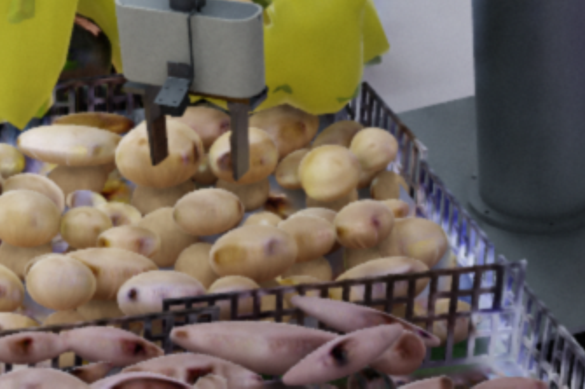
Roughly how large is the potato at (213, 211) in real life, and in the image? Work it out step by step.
Physical size ≈ 7.4 cm
Edges: (172, 211), (242, 211)
Size in pixels = 242 - 172 = 70 px
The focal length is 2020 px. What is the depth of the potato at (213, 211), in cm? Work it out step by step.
Depth = focal length · physical size / size in pixels = 2020 · 7.4 / 70 = 213.5 cm
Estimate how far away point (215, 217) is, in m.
2.019
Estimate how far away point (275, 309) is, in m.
1.976
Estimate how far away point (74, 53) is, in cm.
232.1
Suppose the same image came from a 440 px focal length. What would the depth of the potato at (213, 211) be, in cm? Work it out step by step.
Depth = focal length · physical size / size in pixels = 440 · 7.4 / 70 = 46.5 cm
